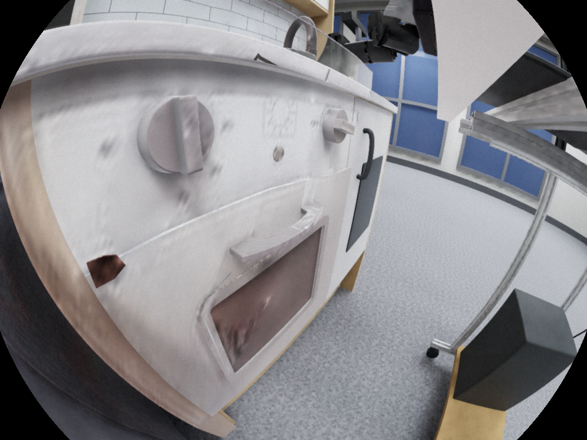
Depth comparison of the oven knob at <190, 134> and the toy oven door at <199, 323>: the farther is the toy oven door.
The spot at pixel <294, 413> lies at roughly 15 in from the camera.
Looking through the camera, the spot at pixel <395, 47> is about 11 in away.
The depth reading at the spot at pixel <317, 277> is 14 in.
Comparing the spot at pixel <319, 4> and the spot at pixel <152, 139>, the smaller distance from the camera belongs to the spot at pixel <152, 139>.
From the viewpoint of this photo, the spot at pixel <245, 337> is 9 in away.
